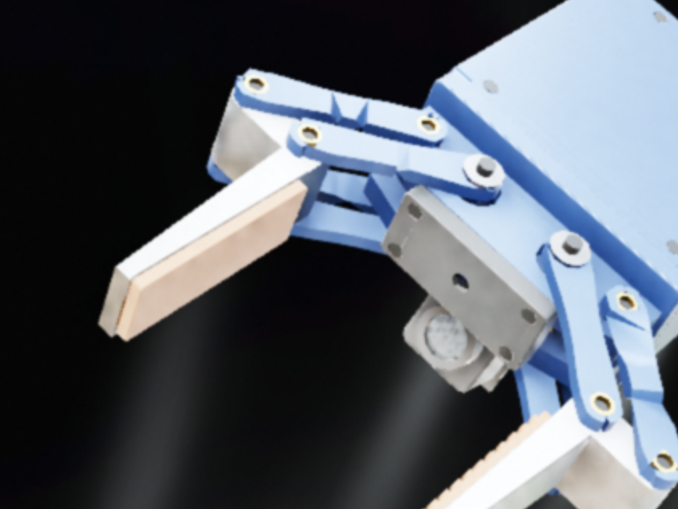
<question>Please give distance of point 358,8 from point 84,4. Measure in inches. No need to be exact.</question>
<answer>7</answer>
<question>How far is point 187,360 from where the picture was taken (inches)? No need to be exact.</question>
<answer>44</answer>
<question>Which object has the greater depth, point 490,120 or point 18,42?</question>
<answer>point 18,42</answer>
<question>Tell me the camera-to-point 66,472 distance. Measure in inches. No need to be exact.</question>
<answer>44</answer>
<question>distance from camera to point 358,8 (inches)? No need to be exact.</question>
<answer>39</answer>
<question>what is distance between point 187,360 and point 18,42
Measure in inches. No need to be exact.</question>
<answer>11</answer>
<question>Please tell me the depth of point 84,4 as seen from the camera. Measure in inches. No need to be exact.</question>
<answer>36</answer>
